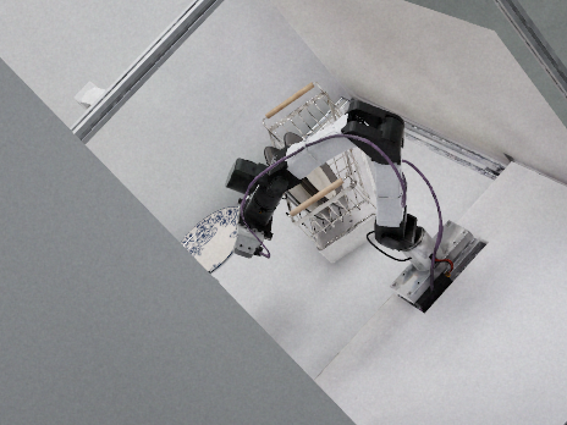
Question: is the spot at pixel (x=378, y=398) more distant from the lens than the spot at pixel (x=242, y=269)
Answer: no

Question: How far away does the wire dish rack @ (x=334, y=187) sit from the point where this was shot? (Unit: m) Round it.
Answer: 3.9 m

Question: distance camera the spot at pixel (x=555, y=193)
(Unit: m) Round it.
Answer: 3.7 m

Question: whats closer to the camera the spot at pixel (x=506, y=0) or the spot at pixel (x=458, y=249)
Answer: the spot at pixel (x=506, y=0)

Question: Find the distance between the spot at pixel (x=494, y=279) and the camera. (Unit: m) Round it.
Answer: 3.6 m

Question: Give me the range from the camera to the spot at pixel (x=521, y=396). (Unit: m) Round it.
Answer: 3.4 m

